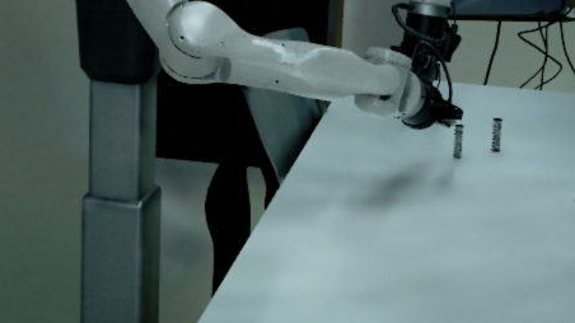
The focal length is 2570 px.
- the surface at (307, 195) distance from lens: 4.26 metres
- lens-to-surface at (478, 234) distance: 4.11 metres
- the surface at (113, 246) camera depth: 4.56 metres
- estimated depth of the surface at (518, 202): 4.26 metres
